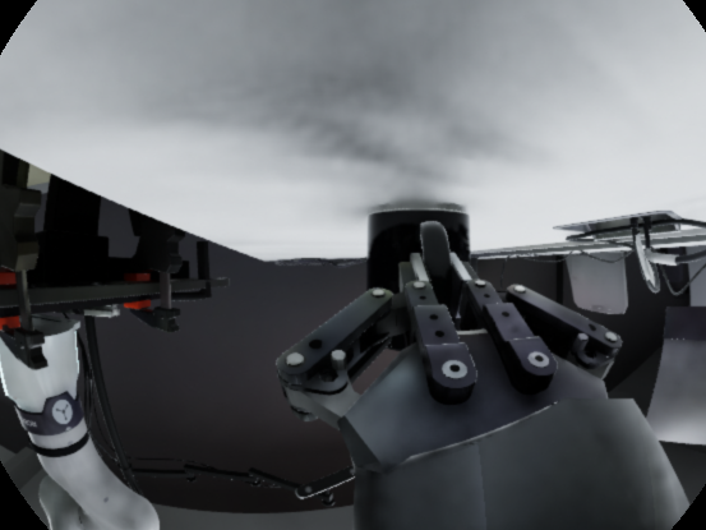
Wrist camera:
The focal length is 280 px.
closest to lens, the spot at (197,170) or the spot at (423,234) ... the spot at (197,170)
the spot at (410,136) to the spot at (70,222) dist ... 36.9 centimeters
the spot at (564,150) camera distance ... 8.3 centimeters
the spot at (501,408) camera depth ... 6.2 centimeters
distance camera to the spot at (410,136) ... 8.7 centimeters
farther item, the spot at (347,287) vs the spot at (70,222) ... the spot at (347,287)
point-to-point distance the spot at (564,150)–the spot at (501,408) ... 9.5 centimeters
